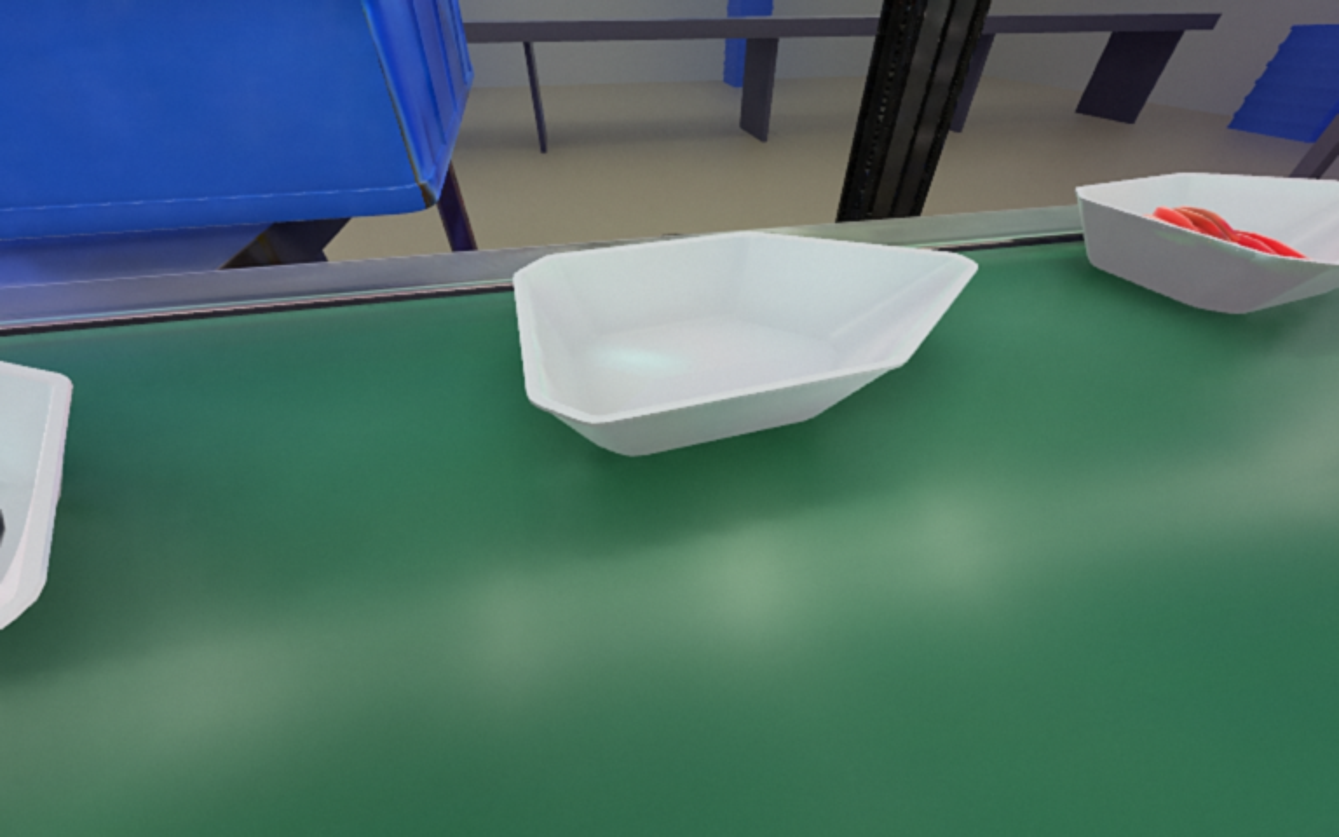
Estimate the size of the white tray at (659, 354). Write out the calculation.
Physical size: about 10.3 cm
Edges: (523, 363), (944, 313)
Apparent size = sqrt((944 - 523)^2 + (363 - 313)^2) = 424 px
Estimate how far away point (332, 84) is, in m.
0.223
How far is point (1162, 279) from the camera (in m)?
0.177
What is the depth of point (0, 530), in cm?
8.8
